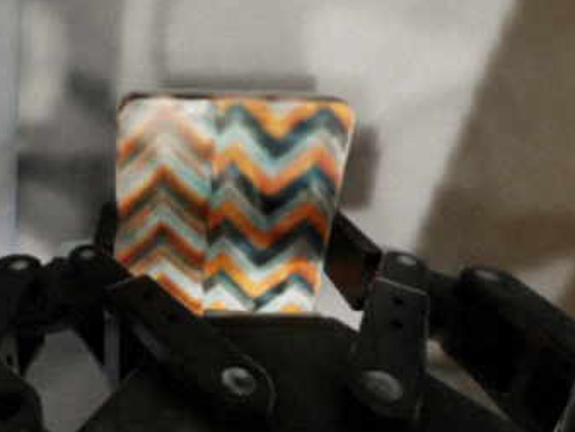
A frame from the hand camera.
How far into the scene is pixel (485,24), counting from the camera? No need to be exact. Answer in a sentence. Answer: I'd say 18 centimeters.
How far into the scene is pixel (528,23), counting from the camera? No need to be exact. Answer in a sentence. Answer: I'd say 19 centimeters.
How far into the scene is pixel (314,422), counting from the camera? No need to be exact. Answer in a sentence. Answer: I'd say 8 centimeters.
How far into the scene is pixel (24,28), counting from the camera? No need to be exact. Answer in a sentence. Answer: I'd say 12 centimeters.
How far into the scene is pixel (519,134), counting from the camera? No need to be exact. Answer in a sentence. Answer: I'd say 21 centimeters.
How far into the scene is pixel (154,186), counting from the camera? No need to be exact. Answer in a sentence. Answer: I'd say 13 centimeters.
From the camera, how far is pixel (376,48)? No need to be exact. Answer in a sentence. Answer: That's 17 centimeters.
Now find how far pixel (314,422) is from pixel (376,48). No need to be exact. Answer in a sentence. Answer: That's roughly 14 centimeters.
